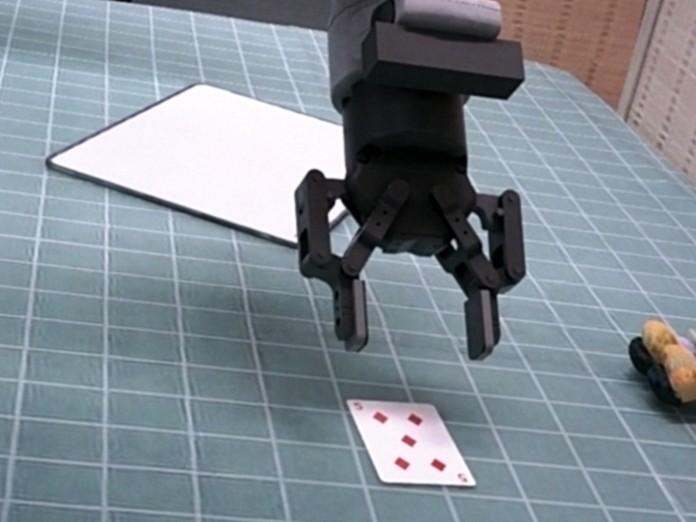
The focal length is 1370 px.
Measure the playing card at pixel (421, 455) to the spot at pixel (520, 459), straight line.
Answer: 0.065 meters
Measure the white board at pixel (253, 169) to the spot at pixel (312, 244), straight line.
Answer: 0.381 meters
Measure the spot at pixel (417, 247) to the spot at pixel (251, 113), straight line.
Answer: 0.503 meters
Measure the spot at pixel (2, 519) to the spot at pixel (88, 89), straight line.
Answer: 0.667 meters
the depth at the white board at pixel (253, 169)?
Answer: 1.146 meters
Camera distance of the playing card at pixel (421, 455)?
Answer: 0.788 meters
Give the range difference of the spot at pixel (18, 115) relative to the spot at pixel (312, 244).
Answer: 0.385 meters
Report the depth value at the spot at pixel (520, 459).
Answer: 0.811 meters
